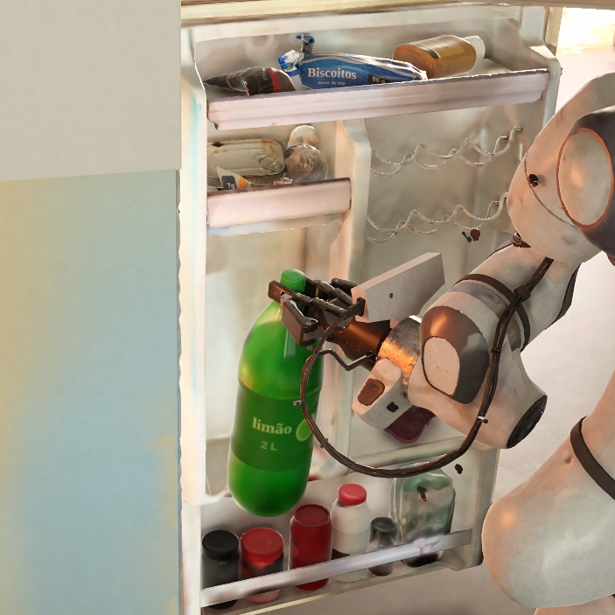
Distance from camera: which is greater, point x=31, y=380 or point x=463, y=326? Point x=463, y=326
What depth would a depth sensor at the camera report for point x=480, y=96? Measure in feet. Roughly 5.2 feet
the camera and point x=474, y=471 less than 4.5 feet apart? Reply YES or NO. NO
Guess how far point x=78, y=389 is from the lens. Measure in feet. Roughly 3.4 feet
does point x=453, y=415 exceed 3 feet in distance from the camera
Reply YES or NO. YES
